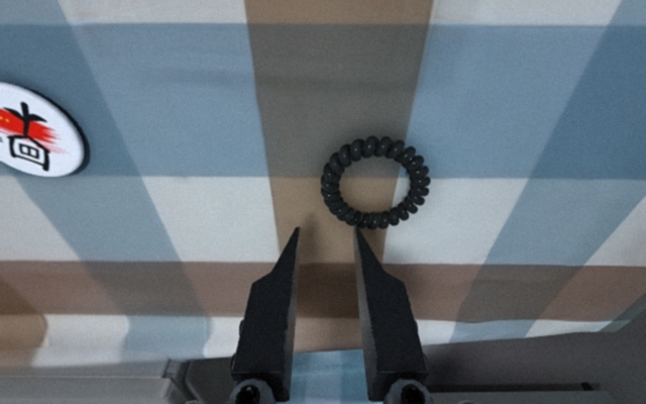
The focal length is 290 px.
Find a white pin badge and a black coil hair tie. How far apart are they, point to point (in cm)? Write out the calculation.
White pin badge: at (32, 152), depth ≈ 12.9 cm
Black coil hair tie: at (365, 147), depth ≈ 12.2 cm
Difference across the image ≈ 14.8 cm
Depth difference = 12.9 − 12.2 = 0.7 cm
Distance = √(difference across the image² + depth difference²) = √(14.8² + 0.7²) = 14.8 cm
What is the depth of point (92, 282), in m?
0.198
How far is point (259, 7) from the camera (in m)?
0.100
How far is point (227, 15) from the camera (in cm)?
10.1
